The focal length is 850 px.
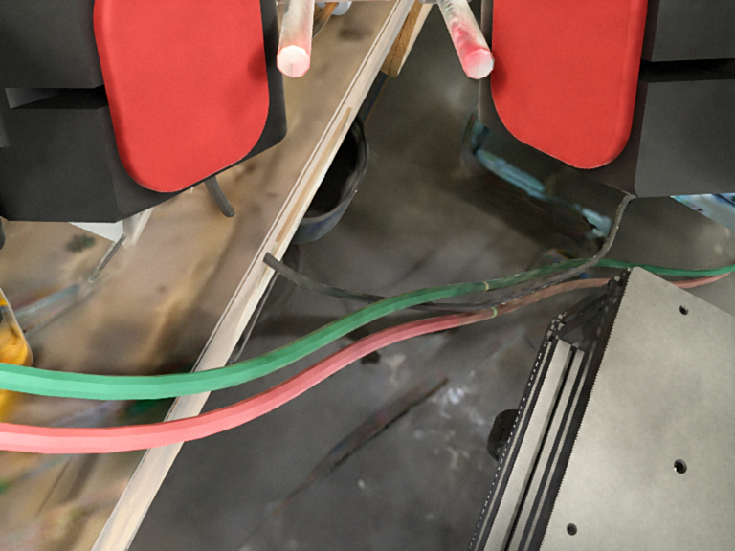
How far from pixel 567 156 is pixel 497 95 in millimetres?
18

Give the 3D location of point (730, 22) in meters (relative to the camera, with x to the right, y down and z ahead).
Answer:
(0.048, -0.033, 0.112)

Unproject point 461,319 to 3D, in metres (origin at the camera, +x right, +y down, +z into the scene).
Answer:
(0.081, 0.038, 0.725)

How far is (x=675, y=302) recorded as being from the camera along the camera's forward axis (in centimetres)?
79.7

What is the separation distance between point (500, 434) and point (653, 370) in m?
0.31

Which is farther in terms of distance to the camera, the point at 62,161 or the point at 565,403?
the point at 565,403

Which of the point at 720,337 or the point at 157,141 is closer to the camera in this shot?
the point at 157,141

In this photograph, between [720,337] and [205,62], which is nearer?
[205,62]

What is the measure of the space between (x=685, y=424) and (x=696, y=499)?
6.5 cm

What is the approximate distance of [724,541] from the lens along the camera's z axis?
0.73m

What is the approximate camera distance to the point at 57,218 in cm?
12.4

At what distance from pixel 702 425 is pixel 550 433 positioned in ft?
0.52

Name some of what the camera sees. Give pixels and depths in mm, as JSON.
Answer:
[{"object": "dark grey cable", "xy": [575, 271], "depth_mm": 876}]

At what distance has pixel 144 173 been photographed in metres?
0.12

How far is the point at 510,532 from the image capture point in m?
0.84

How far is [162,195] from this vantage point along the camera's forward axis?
0.13 metres

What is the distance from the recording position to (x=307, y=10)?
5.43 inches

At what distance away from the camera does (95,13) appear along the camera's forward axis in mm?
110
